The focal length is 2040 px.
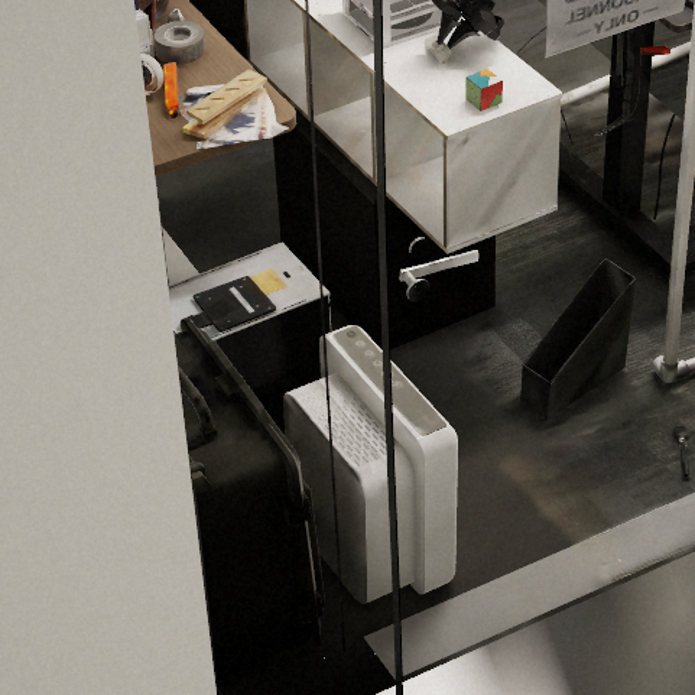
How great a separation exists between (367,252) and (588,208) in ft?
2.743

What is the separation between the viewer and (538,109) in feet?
14.374

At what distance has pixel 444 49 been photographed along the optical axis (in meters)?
4.489

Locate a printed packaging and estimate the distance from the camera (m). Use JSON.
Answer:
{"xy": [257, 124], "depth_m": 4.454}

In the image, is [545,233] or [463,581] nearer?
[463,581]

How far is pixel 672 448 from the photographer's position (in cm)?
467.6

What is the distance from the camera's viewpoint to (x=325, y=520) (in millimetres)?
4336

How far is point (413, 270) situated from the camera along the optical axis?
3.596 m

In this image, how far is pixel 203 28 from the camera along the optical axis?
477.1 centimetres

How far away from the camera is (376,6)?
315.4 cm

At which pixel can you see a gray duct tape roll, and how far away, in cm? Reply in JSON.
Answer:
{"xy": [175, 42], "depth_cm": 463.8}

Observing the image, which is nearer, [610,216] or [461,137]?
[461,137]

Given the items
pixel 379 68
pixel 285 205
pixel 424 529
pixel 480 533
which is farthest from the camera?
pixel 285 205

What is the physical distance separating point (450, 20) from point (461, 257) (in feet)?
3.329

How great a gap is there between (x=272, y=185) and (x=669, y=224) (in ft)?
3.490

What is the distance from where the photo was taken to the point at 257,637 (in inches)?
163.48

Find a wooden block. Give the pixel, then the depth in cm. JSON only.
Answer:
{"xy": [226, 97], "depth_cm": 446.2}

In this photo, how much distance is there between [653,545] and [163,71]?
1515 millimetres

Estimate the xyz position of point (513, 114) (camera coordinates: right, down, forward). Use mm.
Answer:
(354, -495, 4346)

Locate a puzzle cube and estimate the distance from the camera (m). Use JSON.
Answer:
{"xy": [490, 87], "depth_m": 4.317}

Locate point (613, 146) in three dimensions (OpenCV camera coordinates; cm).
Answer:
(67.3, -50.9, 517.4)
